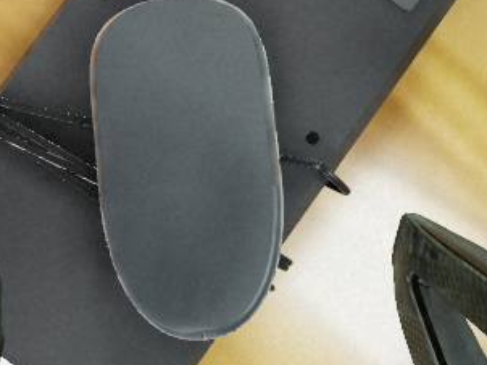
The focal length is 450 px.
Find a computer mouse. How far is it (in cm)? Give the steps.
Location: (212, 121)
Endpoints: (96, 178), (278, 158)
Size in the image = √((278 - 96)² + (178 - 158)²) = 183 px
Actual size ≈ 5.7 cm
Distance = focal length × actual size / size in the image = 450 × 5.7 / 183 = 14.0 cm
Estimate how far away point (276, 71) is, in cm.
17.4
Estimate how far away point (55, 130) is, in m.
0.175
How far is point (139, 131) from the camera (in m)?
0.142
